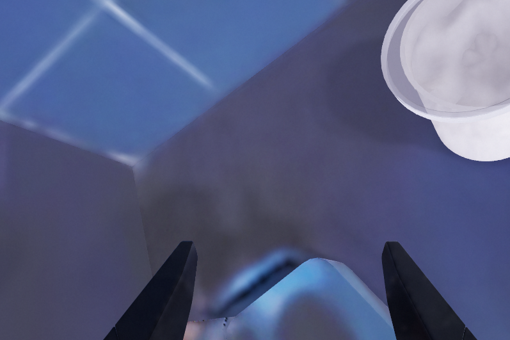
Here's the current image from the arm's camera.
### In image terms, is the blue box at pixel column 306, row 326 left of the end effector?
No.

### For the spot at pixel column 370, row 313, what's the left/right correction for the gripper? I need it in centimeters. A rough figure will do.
7 centimeters right.

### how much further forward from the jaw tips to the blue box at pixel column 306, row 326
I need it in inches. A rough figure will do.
~3 inches.

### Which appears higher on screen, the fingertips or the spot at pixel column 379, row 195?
The spot at pixel column 379, row 195.

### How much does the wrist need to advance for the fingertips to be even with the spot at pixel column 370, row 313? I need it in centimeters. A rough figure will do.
~6 centimeters.

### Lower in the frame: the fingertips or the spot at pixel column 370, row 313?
The spot at pixel column 370, row 313.

